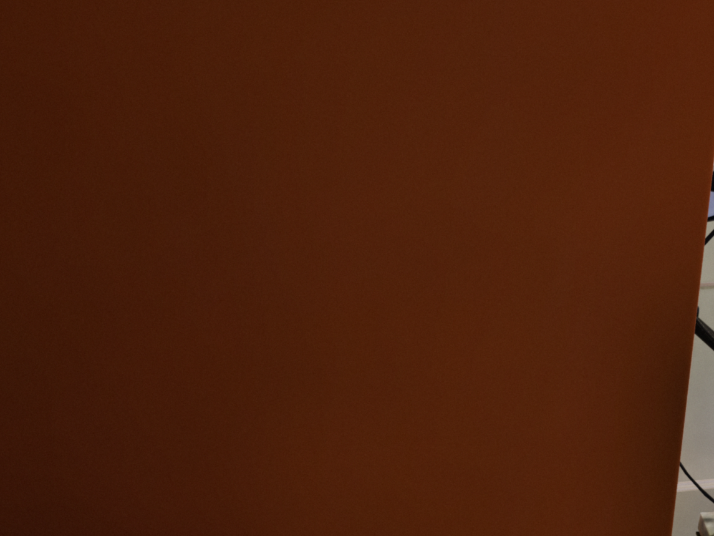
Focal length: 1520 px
the spot at column 535, row 126 observed depth	113.1 cm
nearest pick (the spot at column 476, row 528, the spot at column 598, row 60)	The spot at column 598, row 60
the spot at column 648, row 116 distance to camera	114.2 cm
the spot at column 80, row 225 z distance from camera	111.2 cm
the spot at column 77, row 307 depth from viewpoint	114.3 cm
depth of the spot at column 418, row 103	110.8 cm
